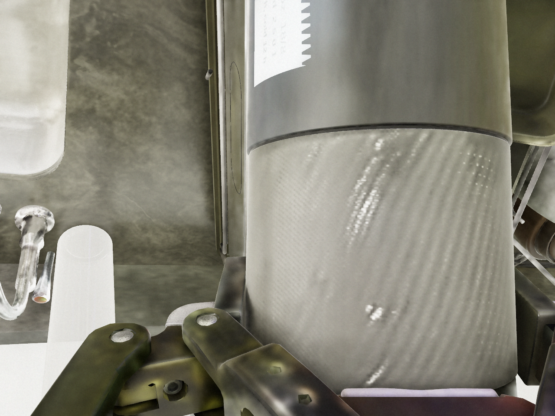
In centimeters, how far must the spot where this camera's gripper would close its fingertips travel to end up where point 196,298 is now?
43.8

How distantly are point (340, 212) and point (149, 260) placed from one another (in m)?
0.525

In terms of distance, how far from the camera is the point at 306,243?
0.111 m

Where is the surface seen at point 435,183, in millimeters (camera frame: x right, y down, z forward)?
(35, -5, 106)

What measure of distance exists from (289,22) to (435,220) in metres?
0.059

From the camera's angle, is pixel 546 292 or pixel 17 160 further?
pixel 546 292

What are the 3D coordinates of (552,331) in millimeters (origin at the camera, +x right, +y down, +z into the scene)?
(67, 30, 116)

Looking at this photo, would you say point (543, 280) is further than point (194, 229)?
Yes

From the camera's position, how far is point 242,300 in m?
0.126

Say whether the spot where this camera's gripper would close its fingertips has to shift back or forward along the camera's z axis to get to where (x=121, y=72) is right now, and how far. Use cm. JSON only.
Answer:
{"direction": "forward", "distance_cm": 28.9}

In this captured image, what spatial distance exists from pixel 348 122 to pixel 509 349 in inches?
2.62

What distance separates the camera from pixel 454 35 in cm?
10.9

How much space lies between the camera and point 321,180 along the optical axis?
0.362 ft

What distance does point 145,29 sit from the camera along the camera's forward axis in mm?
438

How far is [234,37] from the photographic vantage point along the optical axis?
35.1 cm

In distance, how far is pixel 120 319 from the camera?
52.2 centimetres

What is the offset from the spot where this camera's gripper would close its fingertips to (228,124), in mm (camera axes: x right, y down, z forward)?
(-71, -96, 254)

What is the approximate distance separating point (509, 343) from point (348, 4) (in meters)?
0.089

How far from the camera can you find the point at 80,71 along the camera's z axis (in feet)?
1.457

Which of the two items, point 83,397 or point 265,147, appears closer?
point 83,397

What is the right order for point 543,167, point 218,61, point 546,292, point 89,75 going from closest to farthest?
1. point 218,61
2. point 89,75
3. point 543,167
4. point 546,292

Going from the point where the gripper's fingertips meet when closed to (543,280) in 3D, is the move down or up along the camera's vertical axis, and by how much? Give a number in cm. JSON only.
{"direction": "down", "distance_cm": 10.3}

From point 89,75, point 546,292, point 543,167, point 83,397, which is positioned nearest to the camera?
point 83,397

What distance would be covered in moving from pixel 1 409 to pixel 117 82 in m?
0.316

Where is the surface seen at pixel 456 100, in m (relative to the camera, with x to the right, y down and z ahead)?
(0.041, -0.024, 0.108)

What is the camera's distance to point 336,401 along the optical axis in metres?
0.079

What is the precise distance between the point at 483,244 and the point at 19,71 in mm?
599
